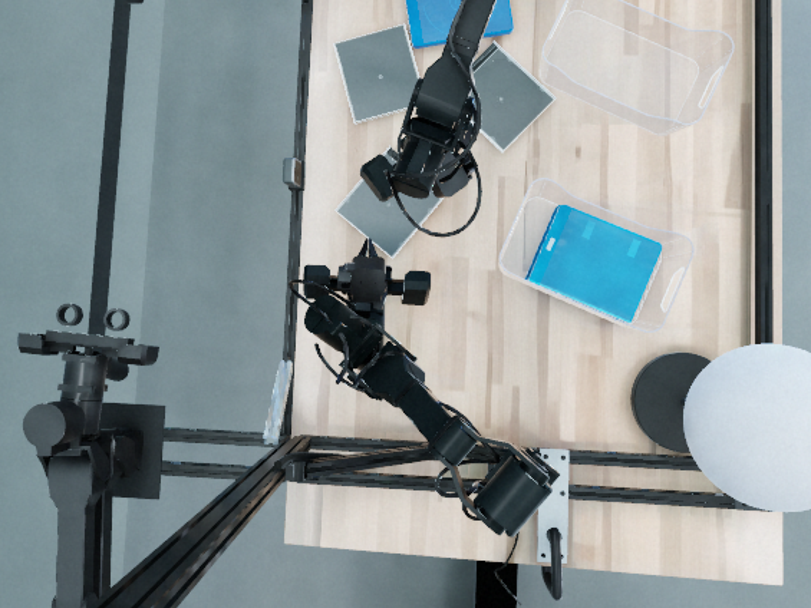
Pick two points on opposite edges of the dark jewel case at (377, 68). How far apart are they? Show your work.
Real size ≈ 14.4 cm
Endpoints: (368, 34), (390, 114)
Apparent size = sqrt((390 - 368)^2 + (114 - 34)^2) = 83 px
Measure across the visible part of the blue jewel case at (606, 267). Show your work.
Real size ≈ 17.2 cm
Endpoints: (544, 241), (647, 284)
Apparent size = sqrt((647 - 544)^2 + (284 - 241)^2) = 112 px
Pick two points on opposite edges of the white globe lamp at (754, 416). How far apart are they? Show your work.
Real size ≈ 18.3 cm
Endpoints: (709, 480), (802, 349)
Apparent size = sqrt((802 - 709)^2 + (480 - 349)^2) = 161 px
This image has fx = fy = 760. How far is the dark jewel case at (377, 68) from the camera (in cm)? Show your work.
Distance from the camera = focal length * real size / apparent size = 760 * 14.4 / 83 = 131.9 cm
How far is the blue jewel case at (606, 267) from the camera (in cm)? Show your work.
Distance from the camera = focal length * real size / apparent size = 760 * 17.2 / 112 = 116.7 cm
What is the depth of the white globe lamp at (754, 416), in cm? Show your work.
Distance from the camera = focal length * real size / apparent size = 760 * 18.3 / 161 = 86.4 cm
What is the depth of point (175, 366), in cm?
201.7
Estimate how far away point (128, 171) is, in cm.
207.5
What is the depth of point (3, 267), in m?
2.075
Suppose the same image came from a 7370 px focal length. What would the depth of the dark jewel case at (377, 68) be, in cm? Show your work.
Distance from the camera = focal length * real size / apparent size = 7370 * 14.4 / 83 = 1278.7 cm
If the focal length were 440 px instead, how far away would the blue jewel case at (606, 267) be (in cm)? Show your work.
Distance from the camera = focal length * real size / apparent size = 440 * 17.2 / 112 = 67.6 cm
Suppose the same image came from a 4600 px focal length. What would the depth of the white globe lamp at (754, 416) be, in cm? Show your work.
Distance from the camera = focal length * real size / apparent size = 4600 * 18.3 / 161 = 522.9 cm
